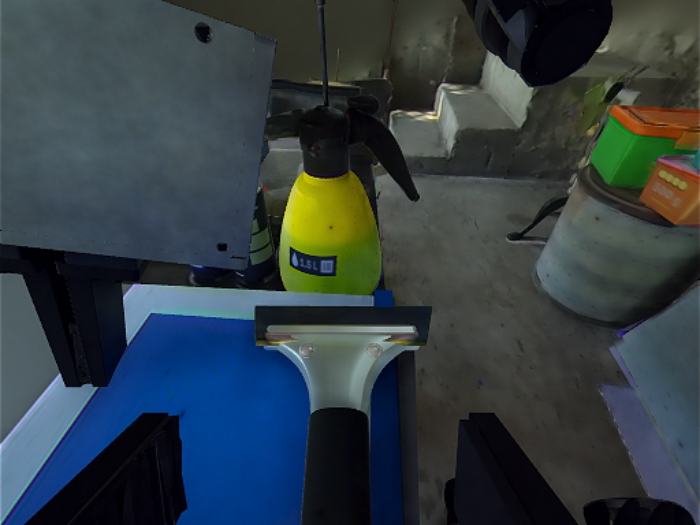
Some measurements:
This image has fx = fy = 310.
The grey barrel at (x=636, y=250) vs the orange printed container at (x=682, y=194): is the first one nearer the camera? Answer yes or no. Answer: No.
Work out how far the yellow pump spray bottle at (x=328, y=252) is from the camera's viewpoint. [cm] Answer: 35.4 centimetres.
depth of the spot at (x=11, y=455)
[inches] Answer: 6.0 inches.
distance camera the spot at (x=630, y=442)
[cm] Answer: 84.2 centimetres.
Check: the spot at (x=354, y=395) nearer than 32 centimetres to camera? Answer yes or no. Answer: Yes.
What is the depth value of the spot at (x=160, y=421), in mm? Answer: 78 millimetres.
